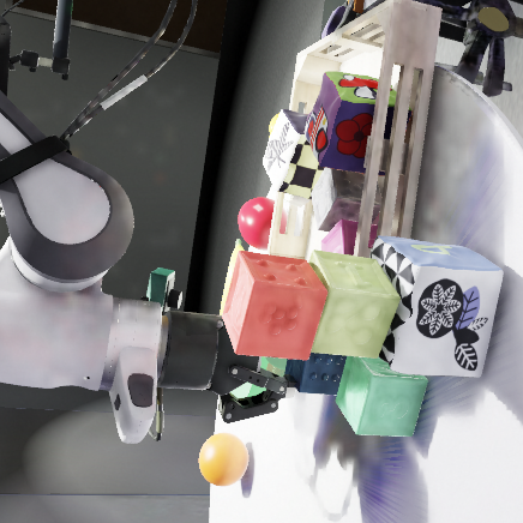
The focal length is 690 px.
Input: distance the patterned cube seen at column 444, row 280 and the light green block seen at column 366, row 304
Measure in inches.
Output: 2
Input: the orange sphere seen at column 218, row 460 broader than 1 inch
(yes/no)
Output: Yes
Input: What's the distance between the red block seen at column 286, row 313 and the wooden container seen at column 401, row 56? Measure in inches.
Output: 12
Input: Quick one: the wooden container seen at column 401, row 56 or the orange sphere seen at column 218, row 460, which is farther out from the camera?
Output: orange sphere
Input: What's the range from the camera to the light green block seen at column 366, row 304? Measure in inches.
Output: 19
